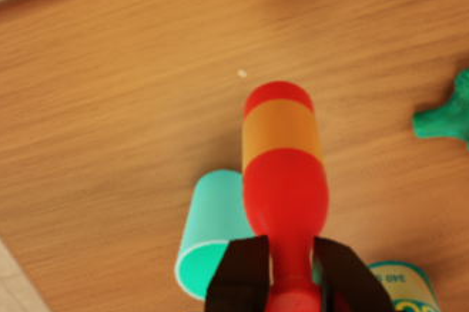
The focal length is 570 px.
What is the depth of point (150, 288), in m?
0.405
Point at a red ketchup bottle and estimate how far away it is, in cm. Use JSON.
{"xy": [297, 168], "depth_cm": 20.0}
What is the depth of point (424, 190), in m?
0.356
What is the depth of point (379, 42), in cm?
30.2
